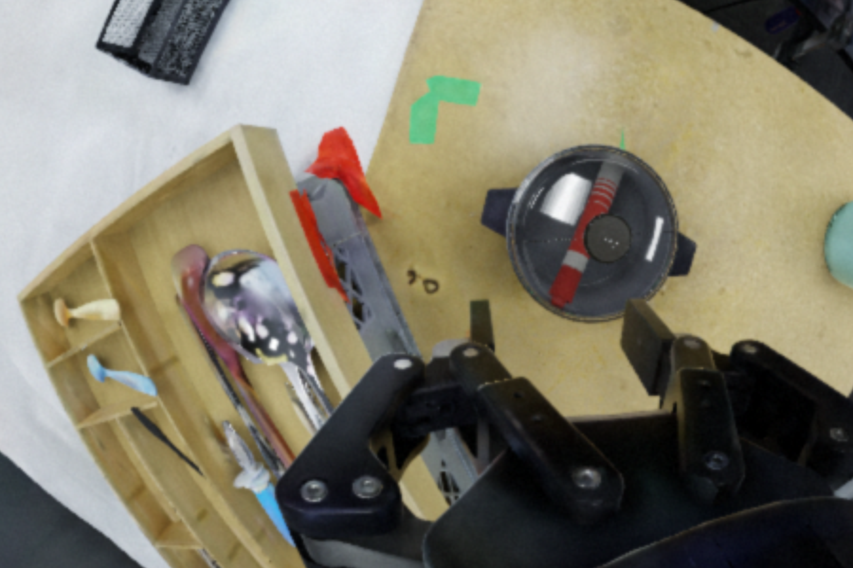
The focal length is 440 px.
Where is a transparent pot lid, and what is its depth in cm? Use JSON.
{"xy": [590, 239], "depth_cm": 26.6}
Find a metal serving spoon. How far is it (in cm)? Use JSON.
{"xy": [258, 320], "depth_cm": 24.0}
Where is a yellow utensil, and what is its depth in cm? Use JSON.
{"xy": [110, 307], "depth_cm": 22.2}
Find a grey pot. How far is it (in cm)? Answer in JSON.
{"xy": [495, 207], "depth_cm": 30.4}
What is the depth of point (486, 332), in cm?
13.6
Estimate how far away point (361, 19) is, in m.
0.329
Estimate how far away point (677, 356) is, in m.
0.114
